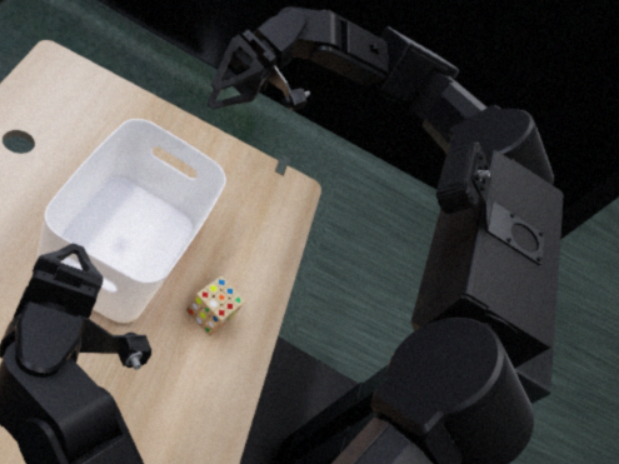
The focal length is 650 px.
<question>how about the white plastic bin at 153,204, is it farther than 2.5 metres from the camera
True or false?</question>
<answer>False.</answer>
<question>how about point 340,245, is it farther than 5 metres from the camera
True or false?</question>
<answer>False.</answer>
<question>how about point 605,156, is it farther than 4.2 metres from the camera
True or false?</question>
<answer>False.</answer>
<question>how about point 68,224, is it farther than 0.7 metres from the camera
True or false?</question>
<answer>True.</answer>
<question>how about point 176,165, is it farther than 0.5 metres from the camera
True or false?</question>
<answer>True.</answer>
